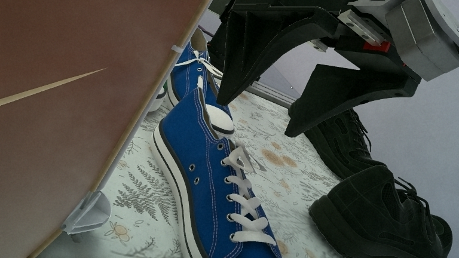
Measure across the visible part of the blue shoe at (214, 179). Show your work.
Real size ≈ 9.2 cm
Edge pixels: (172, 192), (262, 165)
Apparent size = √((262 - 172)² + (192 - 165)²) = 94 px
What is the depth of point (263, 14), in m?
0.309
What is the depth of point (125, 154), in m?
0.414
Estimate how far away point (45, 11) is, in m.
0.099
